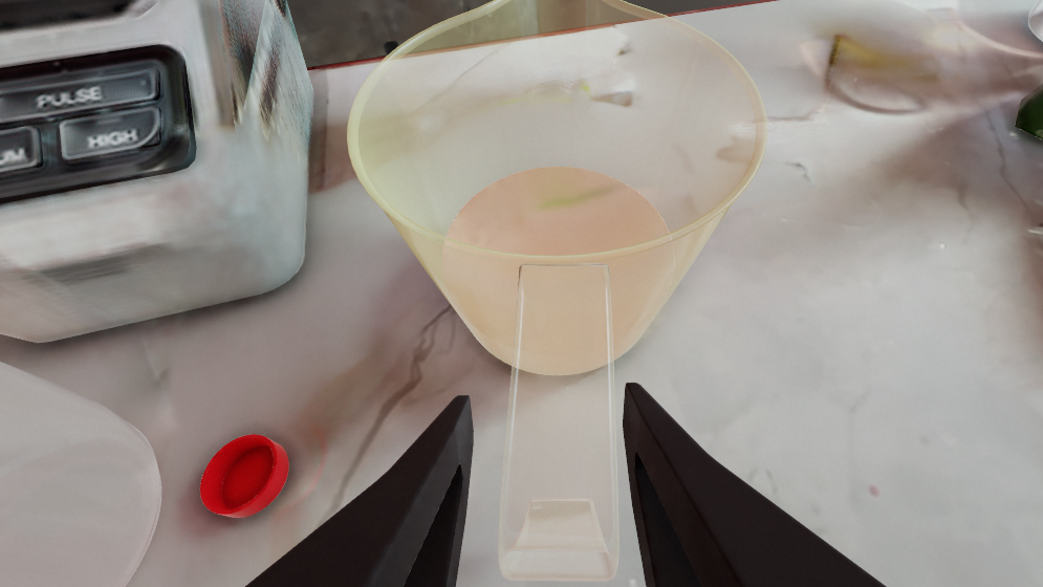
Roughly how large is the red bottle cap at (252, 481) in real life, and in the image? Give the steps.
Physical span ≈ 3.3 cm
Endpoints: (210, 460), (278, 494)
Apparent span = √((278 − 210)² + (494 − 460)²) = 76 px
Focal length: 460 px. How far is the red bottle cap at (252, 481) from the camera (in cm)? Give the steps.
Distance from the camera = focal length × physical span ÷ apparent span = 460 × 3.3 ÷ 76 = 20.0 cm
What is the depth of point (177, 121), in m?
0.19
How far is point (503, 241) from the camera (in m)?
0.23
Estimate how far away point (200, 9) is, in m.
0.20
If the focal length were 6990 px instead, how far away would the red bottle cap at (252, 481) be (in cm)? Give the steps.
Distance from the camera = focal length × physical span ÷ apparent span = 6990 × 3.3 ÷ 76 = 303.5 cm
